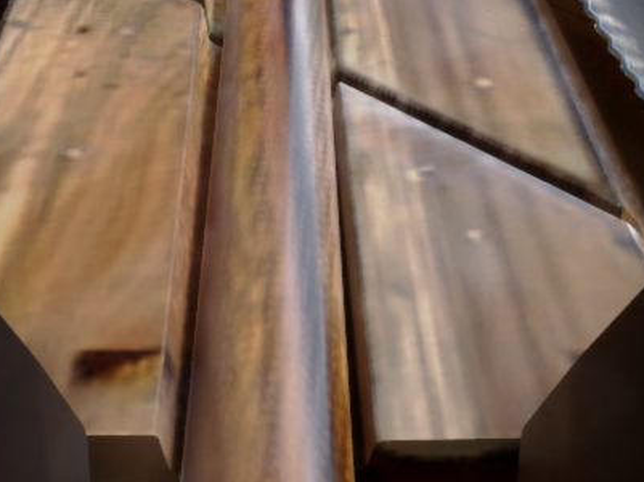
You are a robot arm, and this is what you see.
How much distance separates the camera from pixel (550,85)? 15.0 centimetres, roughly.
In the picture from the camera on the wrist, what's the up/down difference between pixel (550,85) and the gripper's direction line? It's 2.9 centimetres up.
Would the gripper have to move left or right to meet pixel (575,187)? Looks like right.
